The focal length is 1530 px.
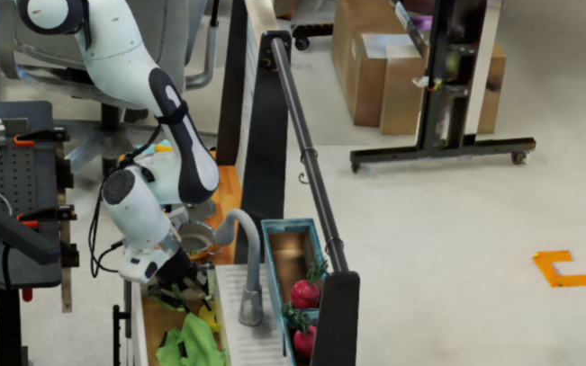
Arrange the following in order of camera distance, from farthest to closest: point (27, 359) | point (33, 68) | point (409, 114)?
point (409, 114)
point (33, 68)
point (27, 359)

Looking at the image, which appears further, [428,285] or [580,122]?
[580,122]

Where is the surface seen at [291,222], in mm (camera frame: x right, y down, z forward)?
(-3, 73, 2825)

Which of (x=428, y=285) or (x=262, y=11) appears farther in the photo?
(x=428, y=285)

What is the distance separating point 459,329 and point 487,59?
2.594ft

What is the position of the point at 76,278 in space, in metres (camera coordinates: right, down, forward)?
(-0.541, 0.238, 3.813)

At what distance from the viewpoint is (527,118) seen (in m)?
4.58

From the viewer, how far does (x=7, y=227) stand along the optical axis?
7.816 ft

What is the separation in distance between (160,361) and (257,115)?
49.3cm

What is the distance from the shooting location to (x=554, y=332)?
12.344 ft

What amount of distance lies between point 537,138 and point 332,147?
61.7 centimetres

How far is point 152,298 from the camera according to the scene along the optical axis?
9.476ft

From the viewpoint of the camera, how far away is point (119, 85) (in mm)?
2708

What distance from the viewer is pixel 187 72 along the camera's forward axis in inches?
183.73

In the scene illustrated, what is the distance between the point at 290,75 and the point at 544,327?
1.44 metres

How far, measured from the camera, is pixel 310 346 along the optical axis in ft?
8.38

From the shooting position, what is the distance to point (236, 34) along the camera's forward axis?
10.054 ft

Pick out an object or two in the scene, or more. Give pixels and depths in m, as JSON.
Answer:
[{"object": "green cloth", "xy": [184, 356], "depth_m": 2.827}, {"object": "grey faucet", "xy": [252, 275], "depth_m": 2.768}, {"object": "red radish", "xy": [303, 295], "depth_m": 2.660}]
